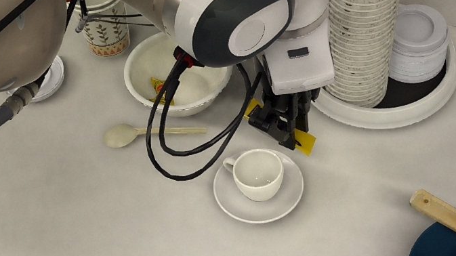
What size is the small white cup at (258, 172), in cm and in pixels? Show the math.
Real size: about 6.7 cm
Endpoints: (245, 152), (274, 194)
Size in pixels = sqrt((274 - 245)^2 + (194 - 152)^2) = 51 px
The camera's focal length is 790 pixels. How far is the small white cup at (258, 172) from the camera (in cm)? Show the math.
Distance from the camera = focal length * real size / size in pixels = 790 * 6.7 / 51 = 103.8 cm
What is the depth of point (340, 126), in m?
1.098
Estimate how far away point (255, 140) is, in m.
1.098
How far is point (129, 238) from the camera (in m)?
1.027
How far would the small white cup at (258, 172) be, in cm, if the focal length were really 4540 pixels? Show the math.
Distance from the camera = focal length * real size / size in pixels = 4540 * 6.7 / 51 = 596.4 cm
